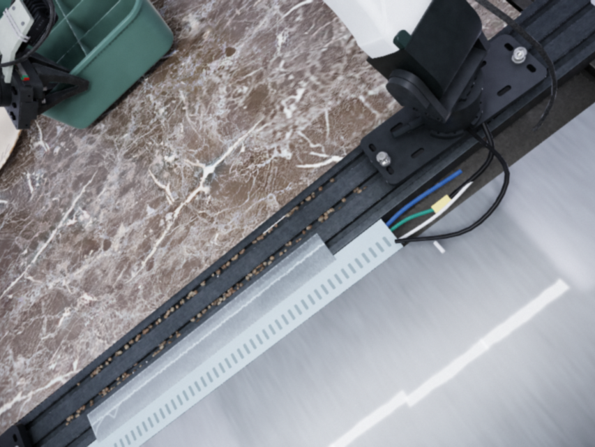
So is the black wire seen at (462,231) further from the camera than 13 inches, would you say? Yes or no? Yes
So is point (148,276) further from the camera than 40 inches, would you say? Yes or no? No
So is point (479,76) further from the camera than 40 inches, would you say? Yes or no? No
